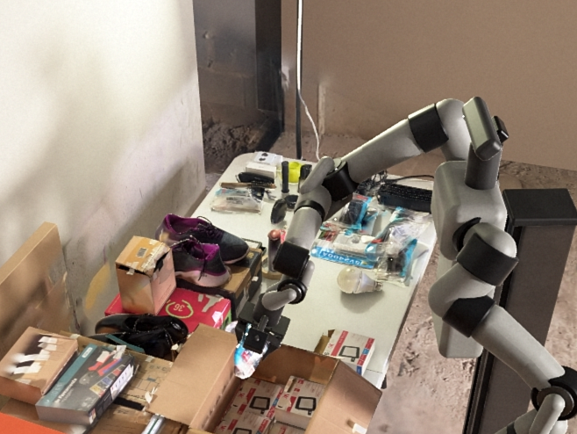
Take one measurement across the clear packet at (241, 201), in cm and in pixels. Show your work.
True size: about 16.0 cm
Edges: (212, 200), (263, 202)
Apparent size = sqrt((263 - 212)^2 + (202 - 200)^2) = 51 px
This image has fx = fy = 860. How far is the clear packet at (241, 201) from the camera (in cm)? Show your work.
Depth = focal length * true size / apparent size = 860 * 16.0 / 51 = 269.8 cm
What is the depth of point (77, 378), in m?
1.845
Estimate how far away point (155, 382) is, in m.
1.887
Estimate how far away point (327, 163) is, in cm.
183.4
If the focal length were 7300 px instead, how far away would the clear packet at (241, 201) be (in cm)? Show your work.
Depth = focal length * true size / apparent size = 7300 * 16.0 / 51 = 2290.2 cm
